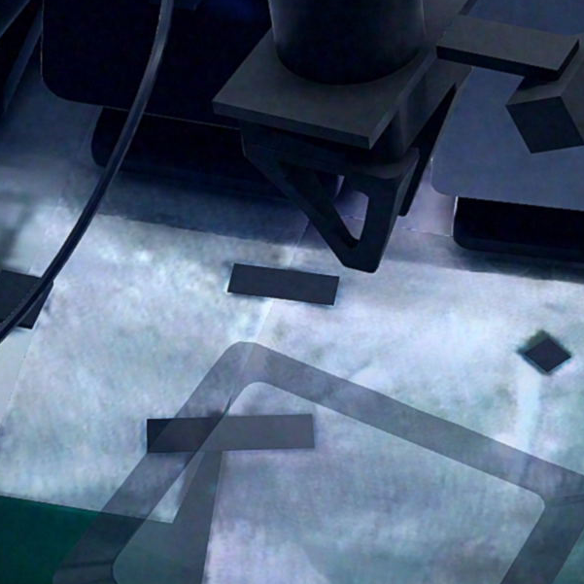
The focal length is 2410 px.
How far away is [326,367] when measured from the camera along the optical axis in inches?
42.11

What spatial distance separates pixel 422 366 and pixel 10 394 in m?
0.183

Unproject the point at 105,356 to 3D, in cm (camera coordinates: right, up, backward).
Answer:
(-8.3, -2.9, -107.3)

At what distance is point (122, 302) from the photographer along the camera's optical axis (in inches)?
43.16

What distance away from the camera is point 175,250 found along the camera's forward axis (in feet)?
3.677

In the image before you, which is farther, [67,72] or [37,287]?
[67,72]

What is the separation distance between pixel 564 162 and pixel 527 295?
7.5cm

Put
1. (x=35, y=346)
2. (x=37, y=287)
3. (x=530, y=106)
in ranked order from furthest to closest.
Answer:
(x=35, y=346)
(x=37, y=287)
(x=530, y=106)

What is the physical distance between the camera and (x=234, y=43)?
1059mm

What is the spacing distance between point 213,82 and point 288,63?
0.570 ft

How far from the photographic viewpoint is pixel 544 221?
3.656 feet

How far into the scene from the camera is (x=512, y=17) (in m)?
1.008

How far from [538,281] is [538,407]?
7.9 centimetres

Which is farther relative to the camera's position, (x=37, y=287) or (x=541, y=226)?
(x=541, y=226)

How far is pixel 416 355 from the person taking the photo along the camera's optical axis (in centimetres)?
107.6

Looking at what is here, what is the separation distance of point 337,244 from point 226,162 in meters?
0.195

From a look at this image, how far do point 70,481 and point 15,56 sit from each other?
26.5cm

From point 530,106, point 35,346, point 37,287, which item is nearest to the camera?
point 530,106

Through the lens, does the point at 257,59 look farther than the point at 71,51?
No

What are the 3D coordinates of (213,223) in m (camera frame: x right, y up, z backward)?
(-0.037, 0.033, -1.134)

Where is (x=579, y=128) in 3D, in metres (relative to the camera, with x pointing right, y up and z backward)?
(0.103, 0.058, -0.859)

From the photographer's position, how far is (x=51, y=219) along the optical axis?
113.4 cm

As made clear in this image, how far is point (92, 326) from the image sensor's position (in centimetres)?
108.5
